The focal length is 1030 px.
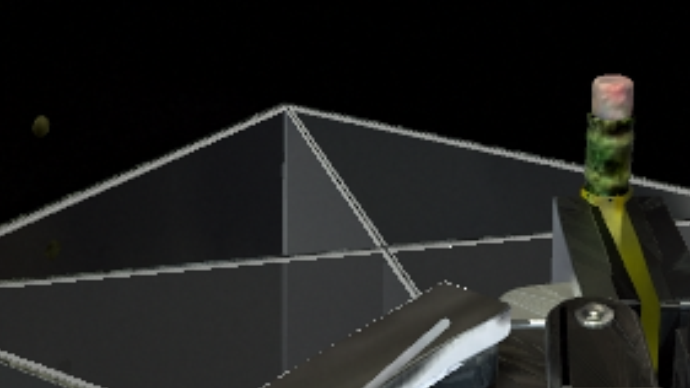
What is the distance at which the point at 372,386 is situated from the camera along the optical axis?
0.098m

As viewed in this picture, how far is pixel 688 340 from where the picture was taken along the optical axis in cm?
12.4

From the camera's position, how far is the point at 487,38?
44.6cm

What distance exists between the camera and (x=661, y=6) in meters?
0.638

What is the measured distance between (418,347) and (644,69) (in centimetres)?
59.4

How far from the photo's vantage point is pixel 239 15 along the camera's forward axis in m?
0.289

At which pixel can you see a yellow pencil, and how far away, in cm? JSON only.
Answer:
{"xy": [617, 121], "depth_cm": 15.4}

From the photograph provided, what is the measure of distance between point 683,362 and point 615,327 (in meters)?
0.013

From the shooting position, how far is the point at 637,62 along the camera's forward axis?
65.8cm

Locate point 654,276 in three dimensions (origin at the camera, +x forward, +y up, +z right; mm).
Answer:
(137, -11, 42)

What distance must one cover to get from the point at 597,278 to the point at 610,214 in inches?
1.00

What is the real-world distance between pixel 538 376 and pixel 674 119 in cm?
57.2

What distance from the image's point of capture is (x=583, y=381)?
0.360 feet

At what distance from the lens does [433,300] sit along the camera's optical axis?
0.121 m

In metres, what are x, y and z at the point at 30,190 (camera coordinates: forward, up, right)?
(0.236, 0.001, -0.070)
